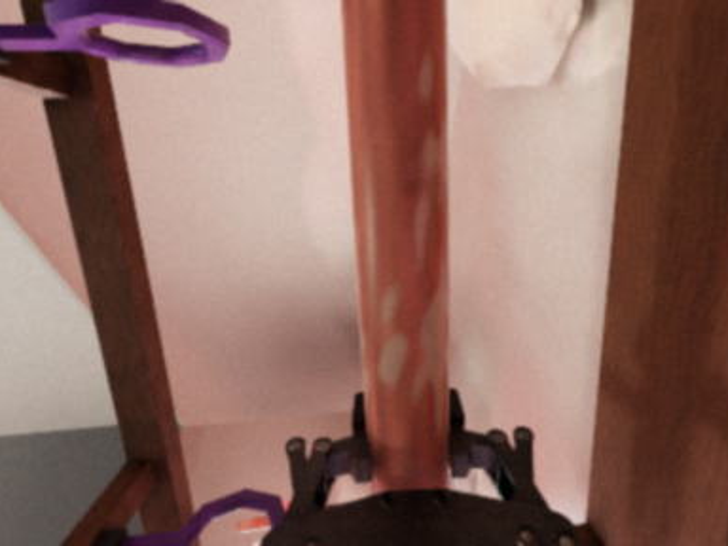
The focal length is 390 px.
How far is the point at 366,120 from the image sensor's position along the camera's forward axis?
11.7cm

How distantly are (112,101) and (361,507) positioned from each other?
0.193m

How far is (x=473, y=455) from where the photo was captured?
0.147 metres

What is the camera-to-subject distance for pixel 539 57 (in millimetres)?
267

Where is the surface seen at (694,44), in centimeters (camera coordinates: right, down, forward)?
(13.5, -9.3, 14.9)

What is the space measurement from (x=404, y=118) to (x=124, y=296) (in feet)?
0.500

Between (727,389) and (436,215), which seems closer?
(436,215)

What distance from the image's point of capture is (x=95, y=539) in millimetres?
164

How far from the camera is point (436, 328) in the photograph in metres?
0.132

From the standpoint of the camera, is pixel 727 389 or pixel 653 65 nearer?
pixel 727 389

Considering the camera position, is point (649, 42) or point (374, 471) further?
point (649, 42)

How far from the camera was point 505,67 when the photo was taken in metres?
0.305

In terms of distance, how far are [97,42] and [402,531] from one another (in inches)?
6.69

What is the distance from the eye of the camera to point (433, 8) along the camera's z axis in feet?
0.358

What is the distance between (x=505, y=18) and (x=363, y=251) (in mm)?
266

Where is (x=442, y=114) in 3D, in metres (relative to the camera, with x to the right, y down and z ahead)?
(0.025, -0.049, 0.119)

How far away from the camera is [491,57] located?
31.8 cm
